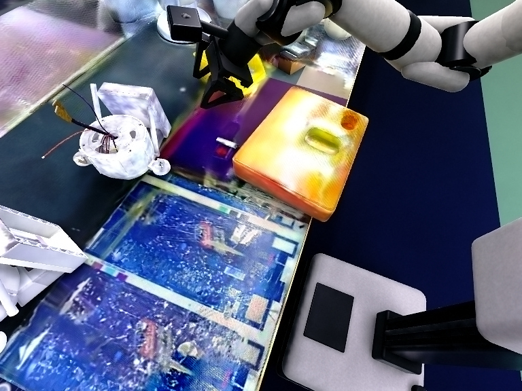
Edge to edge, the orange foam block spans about twenty-two centimetres.
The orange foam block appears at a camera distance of sixty centimetres.
